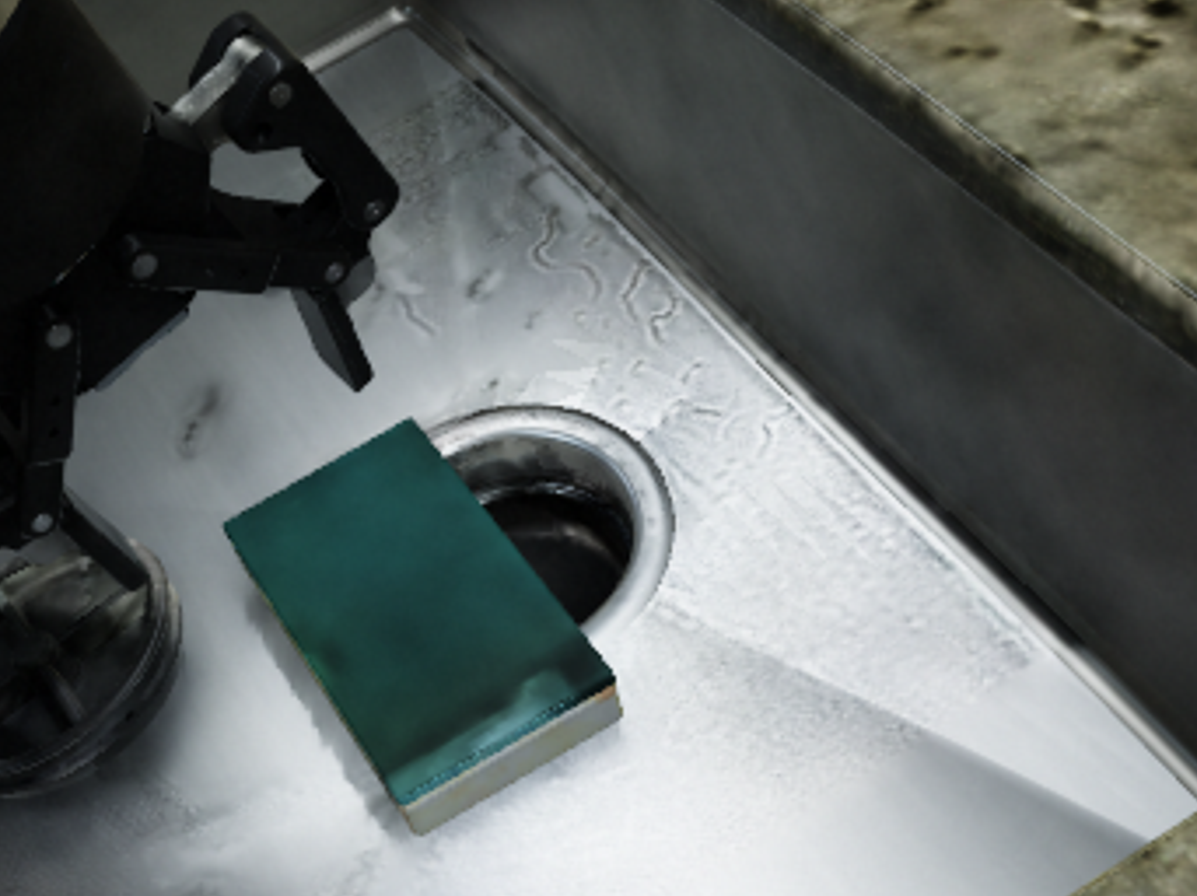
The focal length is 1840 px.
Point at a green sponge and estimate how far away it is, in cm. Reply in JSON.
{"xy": [460, 726], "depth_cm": 52.2}
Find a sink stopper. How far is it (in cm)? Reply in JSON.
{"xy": [40, 712], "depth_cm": 58.9}
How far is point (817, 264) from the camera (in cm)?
54.6
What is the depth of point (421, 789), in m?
0.516
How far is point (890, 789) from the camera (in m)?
0.508
